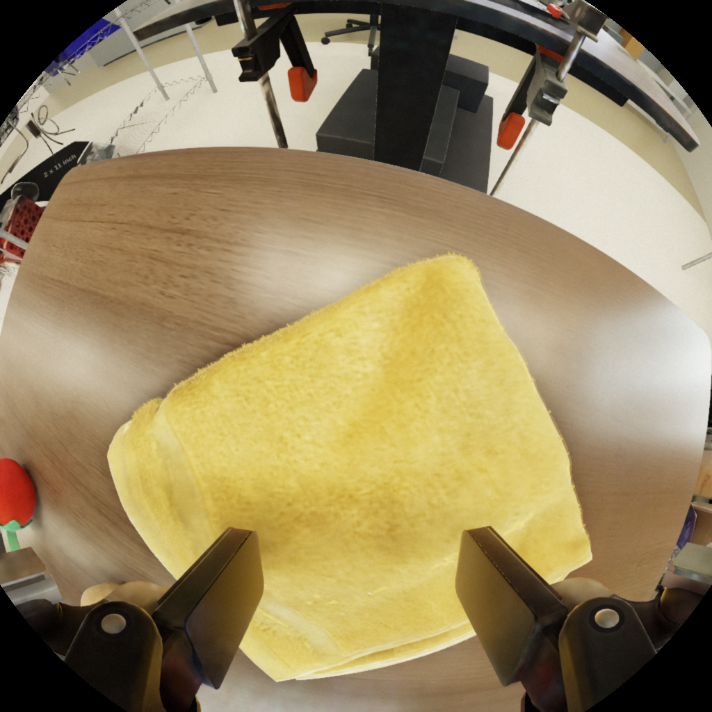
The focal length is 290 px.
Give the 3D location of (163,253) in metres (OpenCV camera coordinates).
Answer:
(-0.101, -0.054, 0.123)

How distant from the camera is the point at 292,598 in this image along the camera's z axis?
83mm

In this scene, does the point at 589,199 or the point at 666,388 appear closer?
the point at 666,388

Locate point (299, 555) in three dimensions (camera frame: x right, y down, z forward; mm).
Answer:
(-19, 68, 82)

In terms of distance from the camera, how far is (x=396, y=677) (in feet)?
0.31

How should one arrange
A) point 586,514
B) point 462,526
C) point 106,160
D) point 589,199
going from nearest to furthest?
point 462,526 → point 586,514 → point 106,160 → point 589,199

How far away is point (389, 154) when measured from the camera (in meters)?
0.36

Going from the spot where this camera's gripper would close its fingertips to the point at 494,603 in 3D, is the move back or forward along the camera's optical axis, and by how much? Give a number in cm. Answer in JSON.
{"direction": "back", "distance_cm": 2.6}

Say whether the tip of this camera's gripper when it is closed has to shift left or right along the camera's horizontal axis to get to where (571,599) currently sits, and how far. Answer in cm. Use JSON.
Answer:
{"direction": "right", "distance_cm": 3.6}

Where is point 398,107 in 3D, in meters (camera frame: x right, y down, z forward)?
(0.054, -0.312, 0.270)

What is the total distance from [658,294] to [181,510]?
300mm

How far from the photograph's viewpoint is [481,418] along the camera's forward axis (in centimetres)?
8.9

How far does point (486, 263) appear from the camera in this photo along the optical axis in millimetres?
123

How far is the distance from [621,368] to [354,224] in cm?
16.7

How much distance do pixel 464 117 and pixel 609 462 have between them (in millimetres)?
1181

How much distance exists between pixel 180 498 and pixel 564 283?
0.20m

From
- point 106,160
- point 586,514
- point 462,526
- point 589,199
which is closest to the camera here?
point 462,526

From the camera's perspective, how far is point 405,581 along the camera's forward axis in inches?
3.39

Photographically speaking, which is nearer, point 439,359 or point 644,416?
point 439,359

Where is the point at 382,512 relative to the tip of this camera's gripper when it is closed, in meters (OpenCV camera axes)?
(0.009, 0.001, 0.028)

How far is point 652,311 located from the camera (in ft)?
0.40

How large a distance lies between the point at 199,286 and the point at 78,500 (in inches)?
6.19

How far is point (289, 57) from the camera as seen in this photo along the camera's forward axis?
20.9 centimetres

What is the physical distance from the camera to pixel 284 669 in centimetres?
7.9

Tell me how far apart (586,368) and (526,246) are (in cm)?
7.0

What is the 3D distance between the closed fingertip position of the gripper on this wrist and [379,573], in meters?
0.03

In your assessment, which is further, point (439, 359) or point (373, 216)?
point (373, 216)
